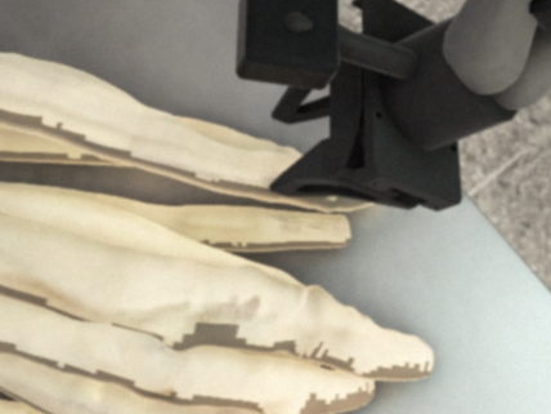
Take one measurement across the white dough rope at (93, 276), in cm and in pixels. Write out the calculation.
Real size: about 4.0 cm
Opposite edges: (84, 320), (101, 240)
Size in pixels = sqrt((101 - 84)^2 + (320 - 240)^2) = 82 px
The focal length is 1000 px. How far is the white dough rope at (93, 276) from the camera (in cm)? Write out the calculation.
Distance = focal length * real size / size in pixels = 1000 * 4.0 / 82 = 48.8 cm
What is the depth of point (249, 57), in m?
0.423
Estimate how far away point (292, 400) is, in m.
0.519
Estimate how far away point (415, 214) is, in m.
0.633
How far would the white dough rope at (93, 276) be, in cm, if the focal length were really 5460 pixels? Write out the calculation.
Distance = focal length * real size / size in pixels = 5460 * 4.0 / 82 = 266.3 cm
